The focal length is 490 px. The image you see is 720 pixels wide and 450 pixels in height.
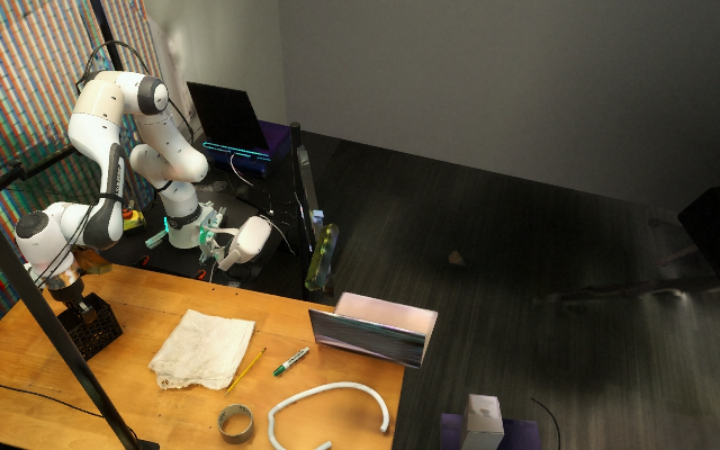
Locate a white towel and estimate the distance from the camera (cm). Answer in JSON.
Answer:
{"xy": [205, 343], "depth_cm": 140.5}

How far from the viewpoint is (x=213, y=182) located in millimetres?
2164

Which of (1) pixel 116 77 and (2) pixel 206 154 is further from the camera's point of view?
(2) pixel 206 154

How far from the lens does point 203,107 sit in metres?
2.124

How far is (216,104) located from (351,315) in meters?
1.146

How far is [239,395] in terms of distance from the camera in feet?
4.297

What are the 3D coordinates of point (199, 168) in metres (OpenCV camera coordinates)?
(-0.517, -0.183, 1.582)

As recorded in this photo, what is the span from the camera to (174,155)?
1.538 meters

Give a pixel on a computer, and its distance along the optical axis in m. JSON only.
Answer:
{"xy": [236, 123], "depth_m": 2.119}

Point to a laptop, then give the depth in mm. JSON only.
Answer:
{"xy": [392, 344], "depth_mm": 1298}

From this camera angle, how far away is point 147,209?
194.0 cm

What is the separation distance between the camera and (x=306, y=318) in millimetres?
1502

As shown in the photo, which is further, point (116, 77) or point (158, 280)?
point (158, 280)

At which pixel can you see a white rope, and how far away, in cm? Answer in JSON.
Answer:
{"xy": [356, 386], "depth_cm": 132.7}

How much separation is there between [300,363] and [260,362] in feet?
0.375

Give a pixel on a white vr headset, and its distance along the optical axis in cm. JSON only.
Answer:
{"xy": [246, 243], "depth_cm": 161.0}

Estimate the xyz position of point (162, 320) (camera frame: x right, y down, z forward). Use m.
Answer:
(-0.597, 0.287, 1.481)

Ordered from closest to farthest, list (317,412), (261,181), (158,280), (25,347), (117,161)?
(117,161)
(317,412)
(25,347)
(158,280)
(261,181)

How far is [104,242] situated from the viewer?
114.8 cm

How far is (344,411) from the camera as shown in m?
1.287

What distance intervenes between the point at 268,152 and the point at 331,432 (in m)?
1.296

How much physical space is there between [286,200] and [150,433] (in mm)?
1085
